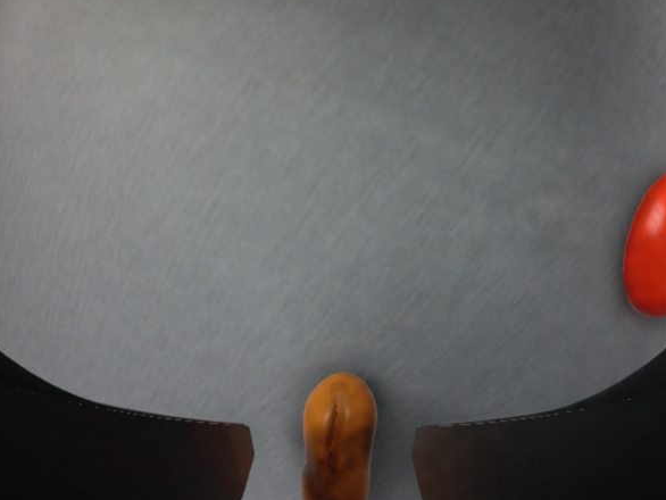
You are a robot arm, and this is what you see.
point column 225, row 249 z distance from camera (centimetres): 8.3
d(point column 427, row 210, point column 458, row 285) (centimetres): 2.2
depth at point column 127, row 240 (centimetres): 8.2
